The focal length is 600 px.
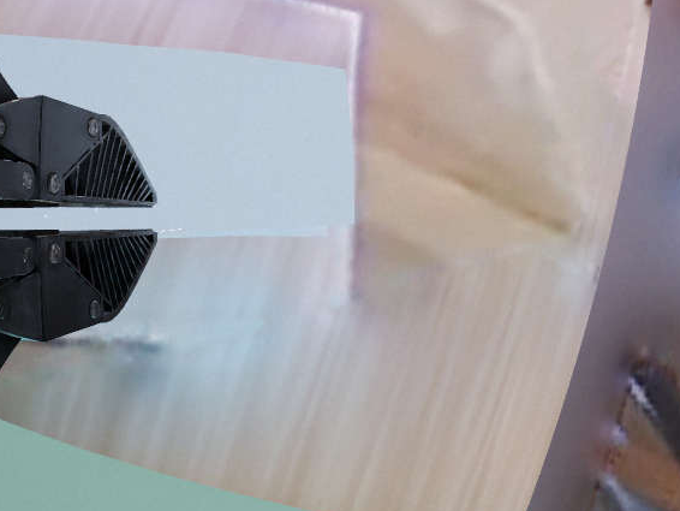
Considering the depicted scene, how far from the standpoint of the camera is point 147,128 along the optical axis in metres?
0.197

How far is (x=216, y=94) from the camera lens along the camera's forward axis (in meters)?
0.205

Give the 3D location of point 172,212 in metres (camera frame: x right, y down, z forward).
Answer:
(-0.055, -0.014, 0.192)

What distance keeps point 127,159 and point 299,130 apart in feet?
0.223

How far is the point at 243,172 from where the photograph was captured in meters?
0.205

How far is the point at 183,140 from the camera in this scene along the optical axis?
0.200 meters

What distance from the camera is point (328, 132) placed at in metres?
0.220

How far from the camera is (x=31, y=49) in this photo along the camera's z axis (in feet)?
0.599

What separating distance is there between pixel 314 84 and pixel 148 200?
0.077 m

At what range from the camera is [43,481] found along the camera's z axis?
0.565 ft

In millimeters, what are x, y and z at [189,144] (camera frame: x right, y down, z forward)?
(-52, -37, 200)

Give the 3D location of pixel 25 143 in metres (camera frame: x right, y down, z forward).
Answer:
(-0.068, -0.023, 0.117)

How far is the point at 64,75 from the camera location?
0.188 meters

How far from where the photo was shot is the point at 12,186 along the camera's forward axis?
0.369ft
